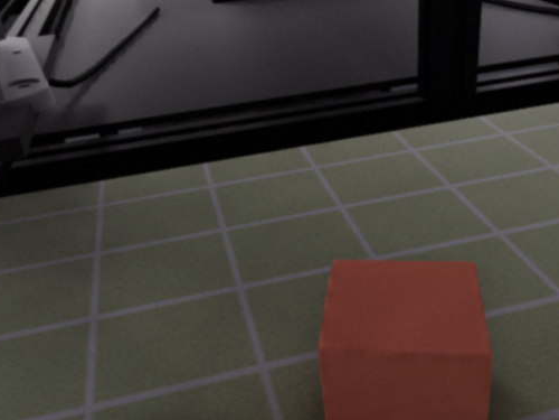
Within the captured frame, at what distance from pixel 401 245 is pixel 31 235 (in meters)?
0.144

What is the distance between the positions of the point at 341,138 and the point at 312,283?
244mm

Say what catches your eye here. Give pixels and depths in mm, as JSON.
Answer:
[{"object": "black wire", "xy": [117, 45], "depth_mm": 592}, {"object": "orange block", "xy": [379, 402], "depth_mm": 134}]

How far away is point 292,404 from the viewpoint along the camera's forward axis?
162 mm

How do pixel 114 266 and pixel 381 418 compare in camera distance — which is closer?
pixel 381 418

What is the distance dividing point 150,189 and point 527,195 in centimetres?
15.8

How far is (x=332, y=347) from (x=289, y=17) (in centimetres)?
58.4

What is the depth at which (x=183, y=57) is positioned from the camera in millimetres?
561

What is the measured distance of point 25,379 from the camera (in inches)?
7.13

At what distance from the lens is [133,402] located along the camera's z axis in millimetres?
169

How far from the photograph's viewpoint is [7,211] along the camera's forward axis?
27.4 centimetres

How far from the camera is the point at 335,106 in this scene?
44.2 centimetres

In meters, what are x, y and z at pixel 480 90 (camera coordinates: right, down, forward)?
(0.142, -0.084, 0.442)

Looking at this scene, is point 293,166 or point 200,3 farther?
point 200,3

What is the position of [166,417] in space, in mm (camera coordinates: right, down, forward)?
(-29, 53, 163)

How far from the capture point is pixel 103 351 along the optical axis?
18.8 cm

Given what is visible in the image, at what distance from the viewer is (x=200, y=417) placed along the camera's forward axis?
0.532 ft

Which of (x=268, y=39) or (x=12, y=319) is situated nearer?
(x=12, y=319)
